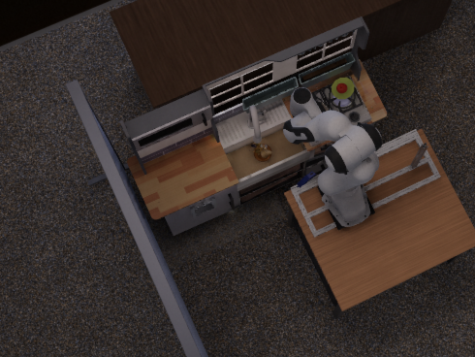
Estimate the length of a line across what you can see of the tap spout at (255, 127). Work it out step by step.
True size ~ 16.0 cm
Endpoints: (251, 105), (258, 143)
Size in pixels = sqrt((258 - 251)**2 + (143 - 105)**2) = 39 px
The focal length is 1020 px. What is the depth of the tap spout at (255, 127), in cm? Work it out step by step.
Depth = focal length * true size / size in pixels = 1020 * 16.0 / 39 = 418.5 cm
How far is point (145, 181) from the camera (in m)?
4.268
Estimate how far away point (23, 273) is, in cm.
468.9
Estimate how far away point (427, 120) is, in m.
4.938
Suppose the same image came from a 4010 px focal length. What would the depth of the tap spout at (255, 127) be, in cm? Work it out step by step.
Depth = focal length * true size / size in pixels = 4010 * 16.0 / 39 = 1645.1 cm
